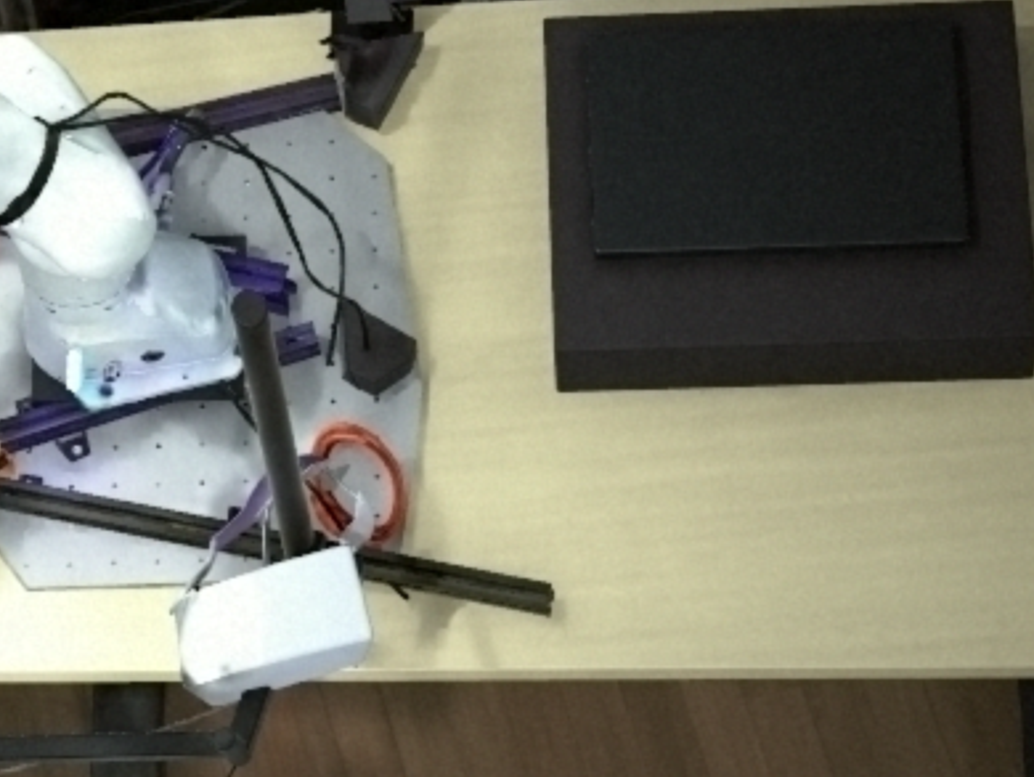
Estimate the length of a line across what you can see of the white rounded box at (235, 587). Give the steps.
Physical size ≈ 16.8 cm
Edge pixels: (169, 607), (352, 553)
Apparent size = √((352 − 169)² + (607 − 553)²) = 191 px
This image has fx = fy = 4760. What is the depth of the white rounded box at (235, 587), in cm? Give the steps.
Depth = focal length × physical size / apparent size = 4760 × 16.8 / 191 = 418.7 cm
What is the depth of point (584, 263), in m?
4.441
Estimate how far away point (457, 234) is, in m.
4.577
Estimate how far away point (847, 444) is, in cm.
443.1
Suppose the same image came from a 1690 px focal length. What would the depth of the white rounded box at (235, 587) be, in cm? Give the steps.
Depth = focal length × physical size / apparent size = 1690 × 16.8 / 191 = 148.6 cm
